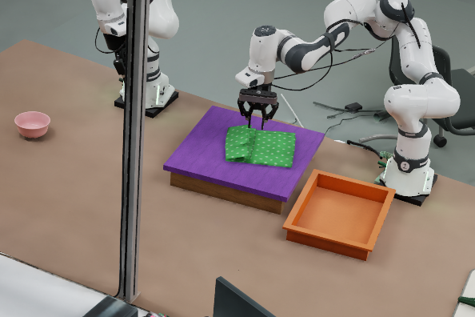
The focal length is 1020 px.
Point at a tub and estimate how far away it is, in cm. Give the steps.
Location: (347, 217)
Opposite edges: (295, 202), (382, 225)
Apparent span = √((382 - 295)² + (225 - 202)²) = 90 px
Real span ≈ 29.5 cm
Distance = focal length × real span / apparent span = 1020 × 29.5 / 90 = 334.3 cm
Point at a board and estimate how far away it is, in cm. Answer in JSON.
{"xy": [196, 162], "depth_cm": 343.7}
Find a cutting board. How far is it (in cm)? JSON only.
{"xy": [465, 315], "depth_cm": 305.4}
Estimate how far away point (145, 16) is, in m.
2.487
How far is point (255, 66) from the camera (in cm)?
329.9
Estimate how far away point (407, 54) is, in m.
3.411
